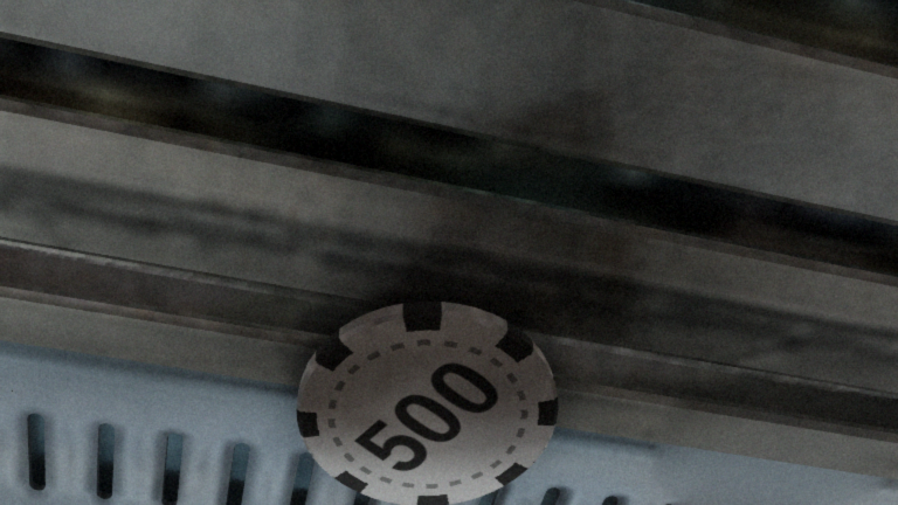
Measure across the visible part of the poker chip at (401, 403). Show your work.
Real span ~ 3.9 cm
Edge pixels: (296, 403), (557, 403)
Span in pixels = 557 - 296 = 261 px
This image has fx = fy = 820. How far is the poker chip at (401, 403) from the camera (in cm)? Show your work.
Distance from the camera = focal length * real span / span in pixels = 820 * 3.9 / 261 = 12.3 cm
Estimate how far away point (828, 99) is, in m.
0.108
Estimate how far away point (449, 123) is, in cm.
10.8
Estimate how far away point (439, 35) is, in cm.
10.2
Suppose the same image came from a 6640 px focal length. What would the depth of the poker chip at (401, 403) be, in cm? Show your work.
Distance from the camera = focal length * real span / span in pixels = 6640 * 3.9 / 261 = 99.2 cm
